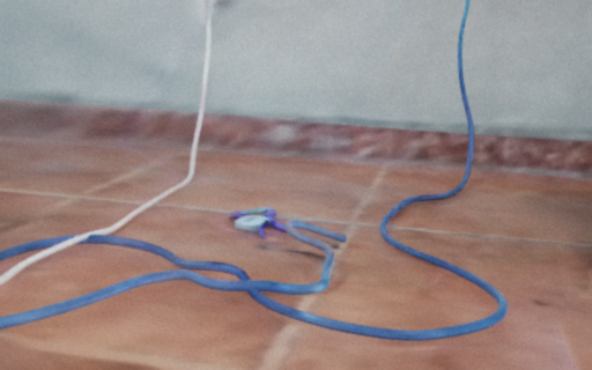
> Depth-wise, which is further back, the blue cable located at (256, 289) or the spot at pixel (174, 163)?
spot at pixel (174, 163)
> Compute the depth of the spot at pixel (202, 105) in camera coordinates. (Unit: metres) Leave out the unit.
1.87
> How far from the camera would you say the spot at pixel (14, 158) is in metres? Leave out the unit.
1.84
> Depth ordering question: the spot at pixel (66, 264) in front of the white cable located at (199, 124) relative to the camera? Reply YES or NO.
YES
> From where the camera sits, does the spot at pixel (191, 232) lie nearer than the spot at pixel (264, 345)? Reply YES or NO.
NO
